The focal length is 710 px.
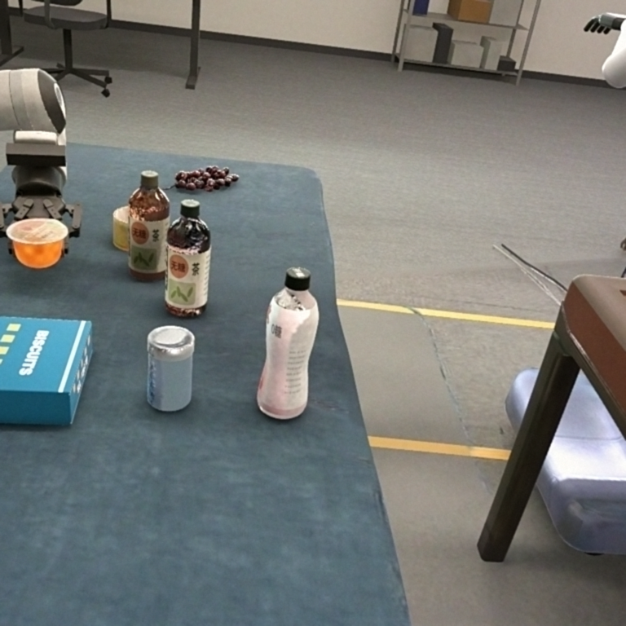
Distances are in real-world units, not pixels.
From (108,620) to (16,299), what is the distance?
60.8 cm

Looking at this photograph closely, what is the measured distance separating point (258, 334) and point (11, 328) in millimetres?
356

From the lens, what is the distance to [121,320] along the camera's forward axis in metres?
1.085

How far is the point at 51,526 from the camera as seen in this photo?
0.731 metres

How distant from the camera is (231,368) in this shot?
3.323 ft

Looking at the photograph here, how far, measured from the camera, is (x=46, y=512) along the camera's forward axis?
0.746m

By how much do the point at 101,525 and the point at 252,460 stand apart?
0.192 meters

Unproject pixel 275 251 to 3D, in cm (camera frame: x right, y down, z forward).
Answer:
(-7.3, -11.9, 136.6)

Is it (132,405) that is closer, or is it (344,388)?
(132,405)

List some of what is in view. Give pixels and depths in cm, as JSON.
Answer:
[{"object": "cylindrical container", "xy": [171, 387], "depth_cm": 89.3}, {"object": "orange cup", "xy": [28, 235], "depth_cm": 109.2}, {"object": "pink drink bottle", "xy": [291, 343], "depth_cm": 86.5}, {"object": "dark brown bottle", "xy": [190, 276], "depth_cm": 107.8}, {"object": "reddish brown bottle", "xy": [145, 200], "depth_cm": 113.1}]

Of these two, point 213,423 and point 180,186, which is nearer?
point 213,423

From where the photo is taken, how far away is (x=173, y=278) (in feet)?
3.556

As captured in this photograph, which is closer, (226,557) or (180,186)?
(226,557)

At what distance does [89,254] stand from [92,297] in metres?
0.155

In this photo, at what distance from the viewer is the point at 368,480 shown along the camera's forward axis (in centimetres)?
85.0

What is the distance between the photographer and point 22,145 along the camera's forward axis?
45.07 inches

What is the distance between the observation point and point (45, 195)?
1180mm

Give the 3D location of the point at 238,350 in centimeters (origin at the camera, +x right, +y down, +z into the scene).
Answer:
(-11.1, 5.7, 105.5)
